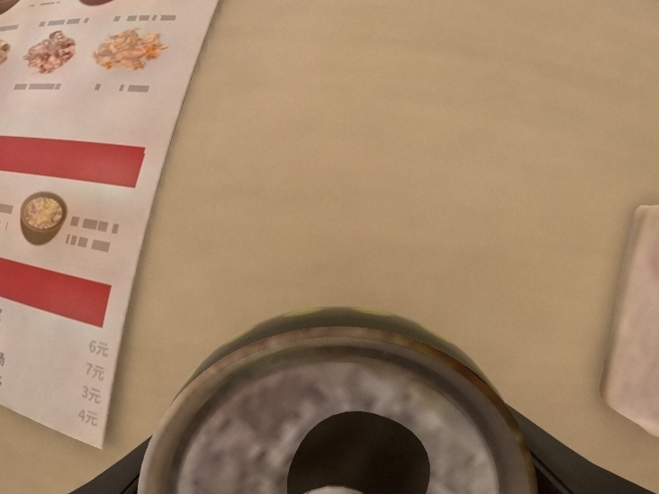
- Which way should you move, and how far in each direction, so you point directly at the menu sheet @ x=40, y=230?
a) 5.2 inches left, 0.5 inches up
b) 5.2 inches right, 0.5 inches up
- a
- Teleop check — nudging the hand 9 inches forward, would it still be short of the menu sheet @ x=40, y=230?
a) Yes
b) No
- b
